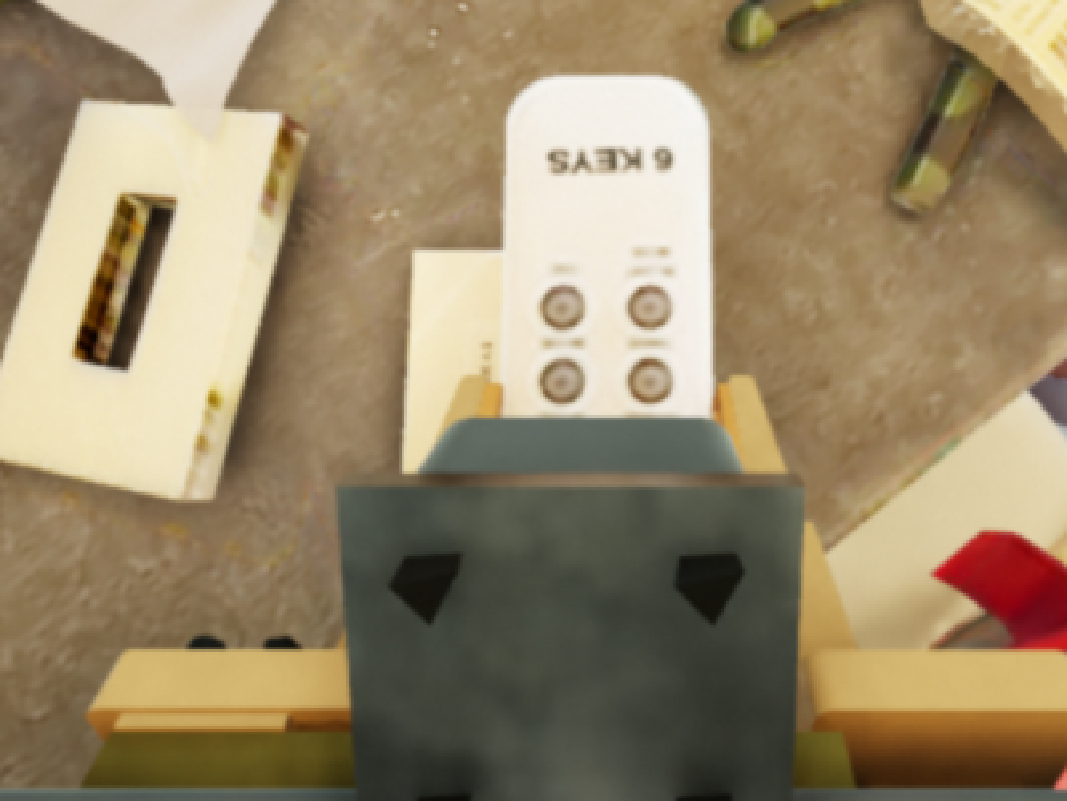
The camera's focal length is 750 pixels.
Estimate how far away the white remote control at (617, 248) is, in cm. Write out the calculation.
True span: about 3.7 cm
Edges: (502, 248), (709, 248)
Span in pixels = 709 - 502 = 207 px
Depth = focal length * true span / span in pixels = 750 * 3.7 / 207 = 13.4 cm
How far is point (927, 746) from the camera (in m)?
0.07
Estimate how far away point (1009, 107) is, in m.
0.24
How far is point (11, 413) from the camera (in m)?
0.21
